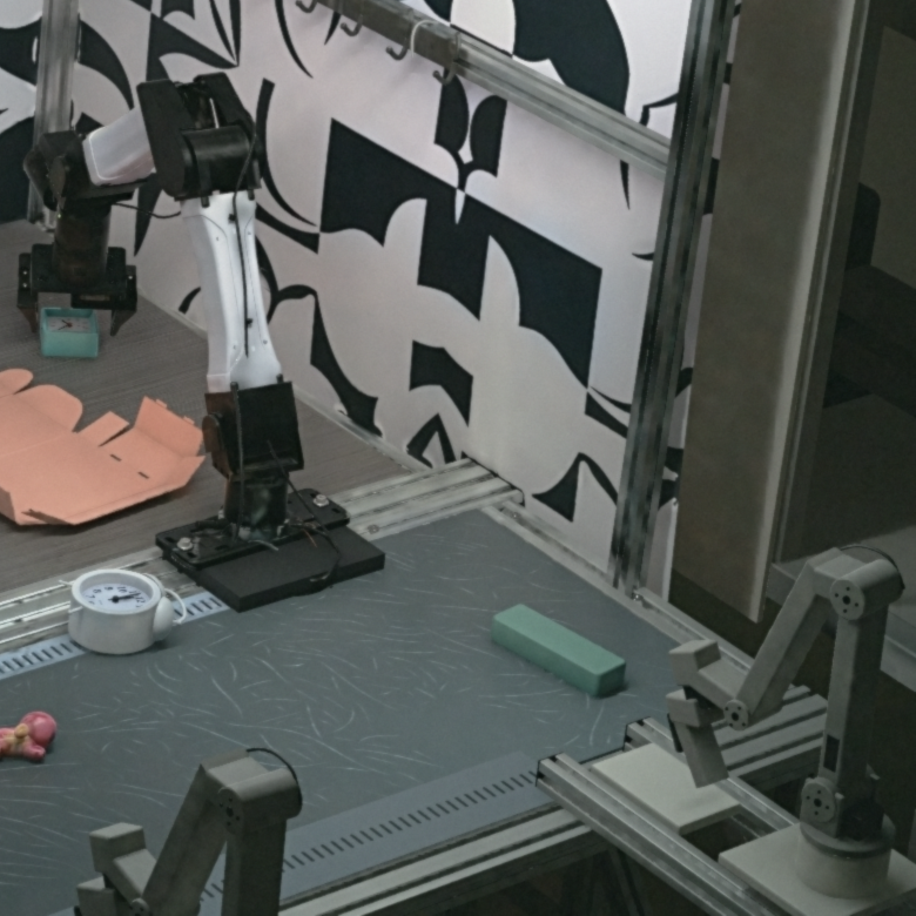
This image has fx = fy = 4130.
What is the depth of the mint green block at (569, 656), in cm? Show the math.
Physical span ~ 14.5 cm
Edge pixels: (494, 615), (621, 684)
Span in the image = sqrt((621 - 494)**2 + (684 - 615)**2) = 145 px
Depth = focal length * physical span / span in the image = 4130 * 14.5 / 145 = 413.0 cm
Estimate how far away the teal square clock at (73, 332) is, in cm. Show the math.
Physical span ~ 6.3 cm
Edge pixels: (39, 332), (98, 332)
Span in the image = 98 - 39 = 59 px
Depth = focal length * physical span / span in the image = 4130 * 6.3 / 59 = 441.0 cm
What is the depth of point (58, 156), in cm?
435.1
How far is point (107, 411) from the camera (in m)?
4.374
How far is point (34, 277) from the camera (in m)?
4.401
